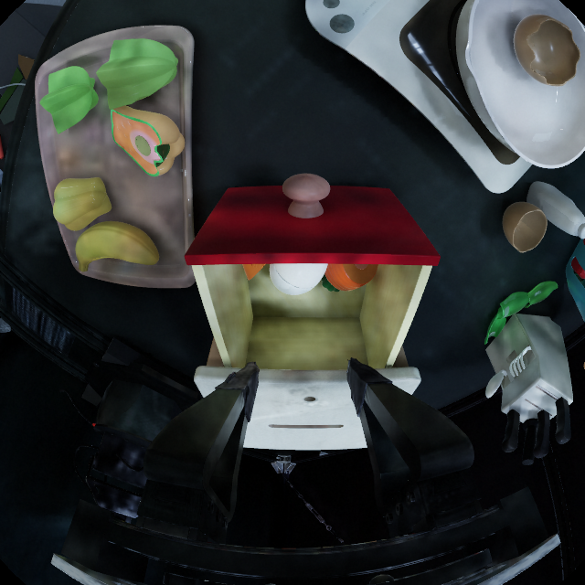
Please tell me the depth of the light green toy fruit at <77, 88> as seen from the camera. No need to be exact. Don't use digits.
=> Ten centimetres.
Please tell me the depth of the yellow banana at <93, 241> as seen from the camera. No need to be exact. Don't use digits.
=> Eighteen centimetres.
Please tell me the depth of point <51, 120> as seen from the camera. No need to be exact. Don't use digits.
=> Thirteen centimetres.
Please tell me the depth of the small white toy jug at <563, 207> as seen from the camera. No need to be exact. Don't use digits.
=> Thirteen centimetres.
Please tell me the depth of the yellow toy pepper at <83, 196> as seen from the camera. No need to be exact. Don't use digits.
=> Seventeen centimetres.
